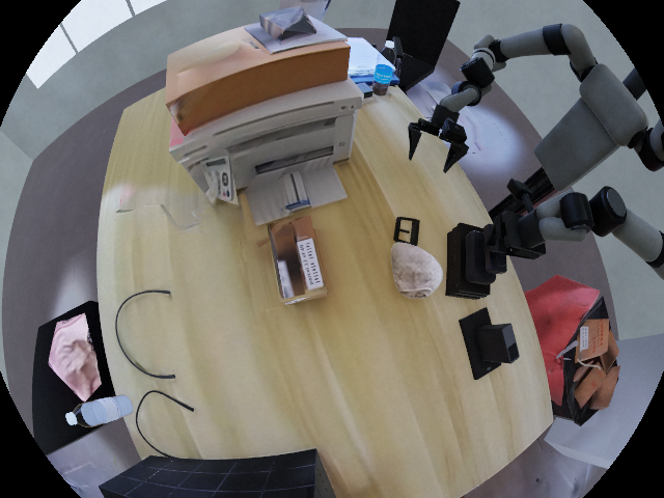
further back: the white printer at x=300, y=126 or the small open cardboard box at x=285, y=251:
the small open cardboard box
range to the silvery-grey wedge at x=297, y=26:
327 millimeters
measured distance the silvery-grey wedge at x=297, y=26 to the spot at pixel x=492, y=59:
496 millimeters
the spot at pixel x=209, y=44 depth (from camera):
357 millimeters
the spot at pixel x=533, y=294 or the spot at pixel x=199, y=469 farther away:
the spot at pixel x=533, y=294
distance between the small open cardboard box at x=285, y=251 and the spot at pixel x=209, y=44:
530 millimeters
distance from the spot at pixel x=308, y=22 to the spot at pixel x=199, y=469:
1000 millimeters
